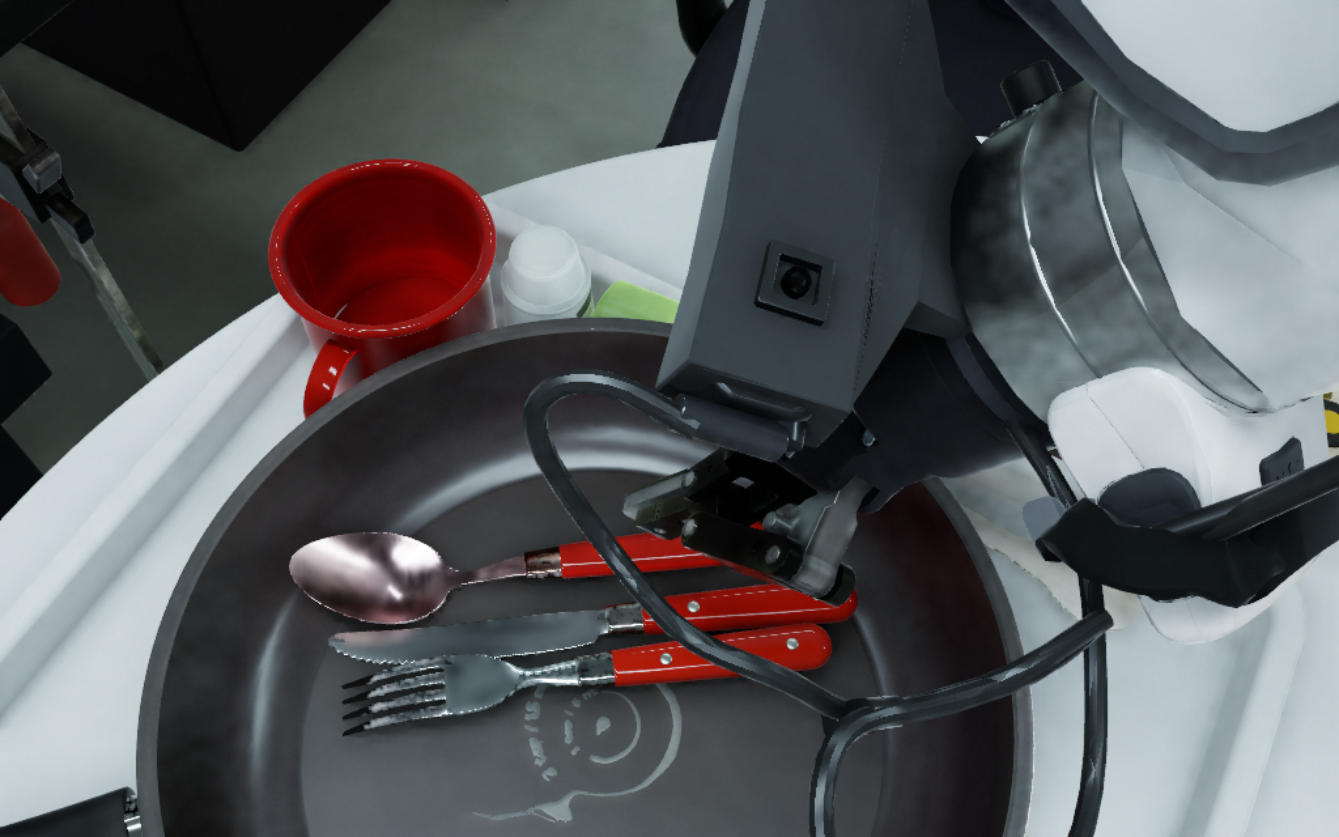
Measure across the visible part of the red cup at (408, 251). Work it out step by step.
True size ≈ 8.9 cm
Opposite edges: (291, 308), (490, 212)
Size in the image = √((490 - 291)² + (308 - 212)²) = 221 px
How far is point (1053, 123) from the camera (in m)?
0.292
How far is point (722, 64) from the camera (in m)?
1.066
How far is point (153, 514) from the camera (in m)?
0.546
